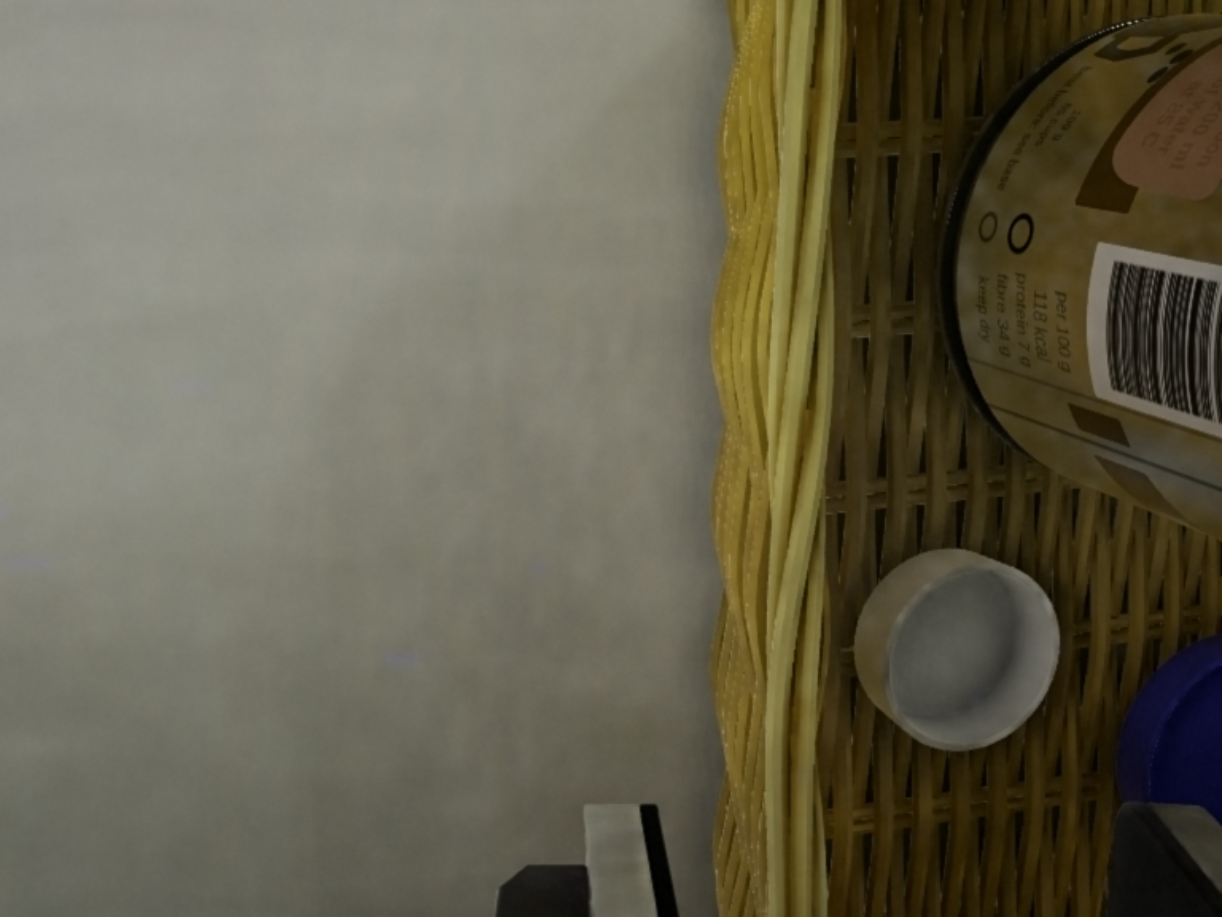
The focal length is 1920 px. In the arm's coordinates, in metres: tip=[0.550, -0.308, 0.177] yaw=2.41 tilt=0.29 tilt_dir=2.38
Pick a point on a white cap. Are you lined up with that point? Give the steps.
White cap: pixel (985, 640)
Where the gripper would land: (456, 522)
Gap right in the picture ≈ 0.084 m
Gap up in the picture ≈ -0.024 m
Picture right, in the arm's axes = (cos(yaw), sin(yaw)) = (cos(2.41), sin(2.41)) = (-0.744, 0.668)
Picture up, in the arm's axes = (-sin(yaw), cos(yaw)) = (-0.668, -0.744)
Move = gap right * picture right + gap up * picture up = 0.084 * (-0.744, 0.668) + (-0.024) * (-0.668, -0.744) = (-0.046, 0.074) m
Goal = tip + move = (0.550, -0.308) + (-0.046, 0.074) = (0.504, -0.234) m
Distance to move = sqrt((-0.046)^2 + 0.074^2) = 0.087 m
Lined up (within 0.02 m)? 0.087 >= 0.02, so no
